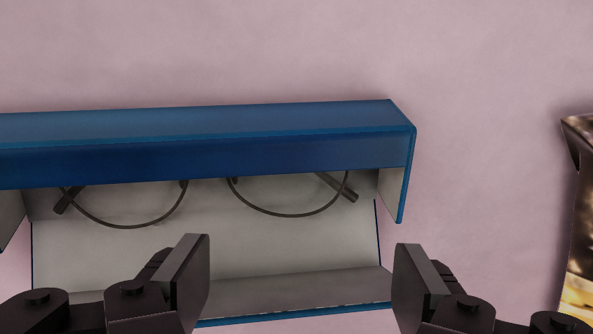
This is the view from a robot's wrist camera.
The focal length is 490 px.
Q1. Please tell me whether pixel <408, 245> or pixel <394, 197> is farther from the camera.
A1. Pixel <394, 197>.

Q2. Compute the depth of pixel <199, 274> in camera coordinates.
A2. Around 5.5 in.

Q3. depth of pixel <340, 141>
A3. Around 7.2 in.

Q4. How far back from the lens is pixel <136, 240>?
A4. Around 8.6 in.

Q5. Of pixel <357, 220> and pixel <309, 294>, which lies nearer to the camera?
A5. Pixel <309, 294>.

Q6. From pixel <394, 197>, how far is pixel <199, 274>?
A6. Around 3.9 in.

